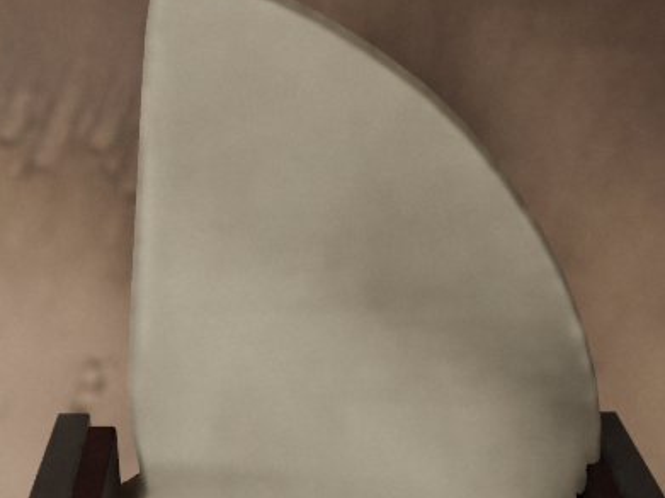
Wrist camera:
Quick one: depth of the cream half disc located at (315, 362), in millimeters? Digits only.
102
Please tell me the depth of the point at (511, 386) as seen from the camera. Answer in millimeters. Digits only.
105
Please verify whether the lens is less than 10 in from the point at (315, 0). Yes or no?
Yes
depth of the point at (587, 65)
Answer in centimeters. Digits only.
14.8
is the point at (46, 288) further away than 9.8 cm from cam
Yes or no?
Yes
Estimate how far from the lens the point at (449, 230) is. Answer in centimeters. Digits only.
10.1
